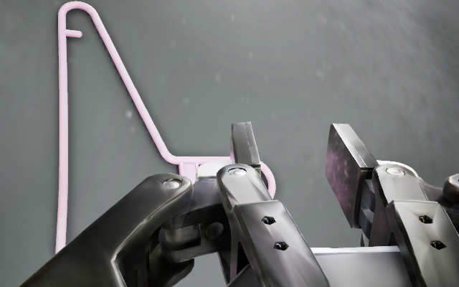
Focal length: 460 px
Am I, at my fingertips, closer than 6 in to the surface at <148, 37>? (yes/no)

No

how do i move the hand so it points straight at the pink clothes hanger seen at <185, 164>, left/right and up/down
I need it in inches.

Left by 2.1 in, down by 4.9 in

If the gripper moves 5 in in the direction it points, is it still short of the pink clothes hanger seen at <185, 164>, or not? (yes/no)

Yes

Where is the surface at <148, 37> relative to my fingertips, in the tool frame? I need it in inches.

Left by 3.6 in, down by 1.1 in, forward by 12.8 in

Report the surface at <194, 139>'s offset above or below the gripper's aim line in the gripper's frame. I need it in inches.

Down by 4.4 in

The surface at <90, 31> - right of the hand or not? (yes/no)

No

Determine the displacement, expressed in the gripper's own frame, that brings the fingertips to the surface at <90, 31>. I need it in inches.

Left by 5.7 in, down by 0.7 in, forward by 12.2 in

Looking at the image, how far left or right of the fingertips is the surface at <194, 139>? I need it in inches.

Left by 1.8 in

